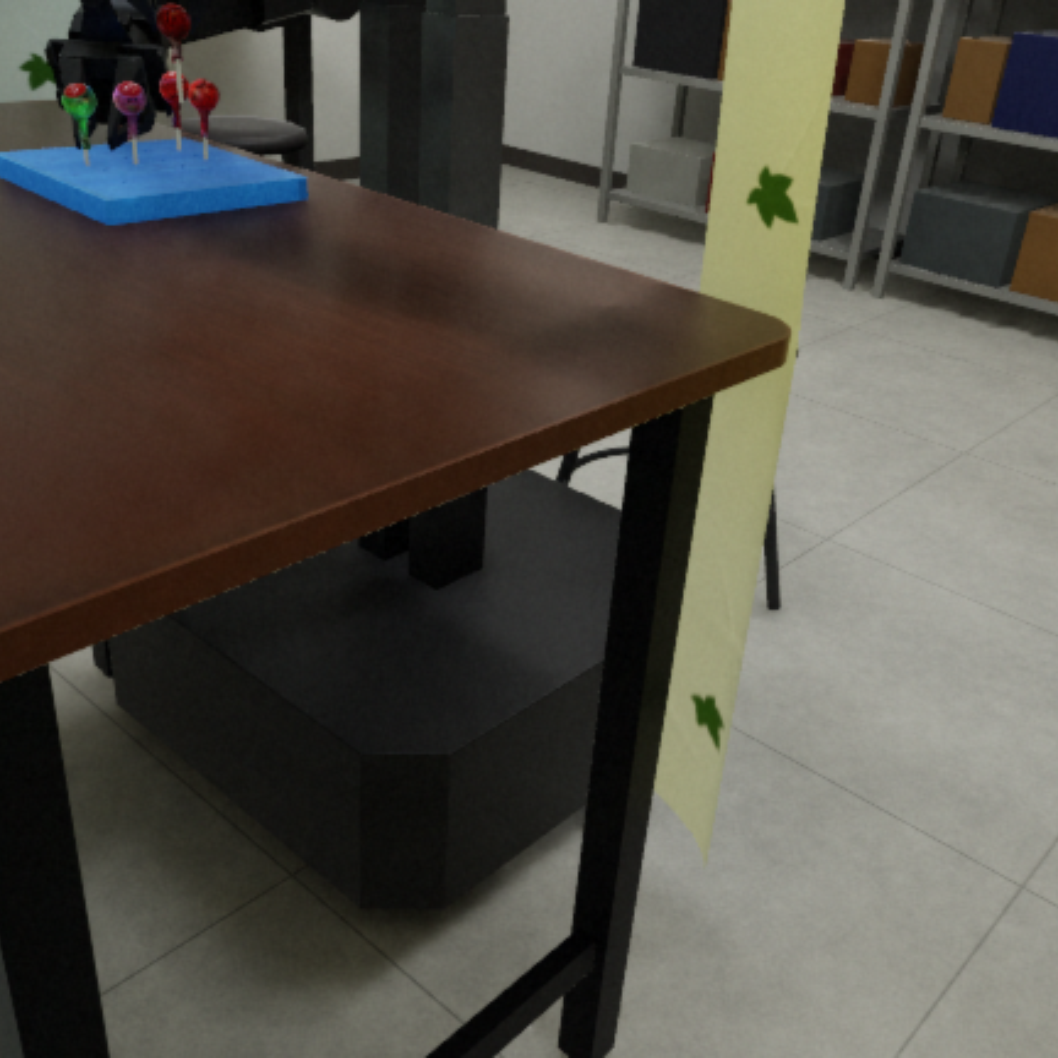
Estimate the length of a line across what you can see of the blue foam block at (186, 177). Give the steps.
Actual size ≈ 20.7 cm
Edges: (27, 190), (286, 170)
Size in the image = √((286 - 27)² + (190 - 170)²) = 260 px
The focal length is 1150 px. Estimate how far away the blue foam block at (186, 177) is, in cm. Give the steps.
Depth = focal length · actual size / size in the image = 1150 · 20.7 / 260 = 91.6 cm
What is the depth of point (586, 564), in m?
1.47
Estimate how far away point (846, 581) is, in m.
1.97
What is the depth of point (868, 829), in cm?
142.2
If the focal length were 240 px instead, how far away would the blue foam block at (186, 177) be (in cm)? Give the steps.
Depth = focal length · actual size / size in the image = 240 · 20.7 / 260 = 19.1 cm
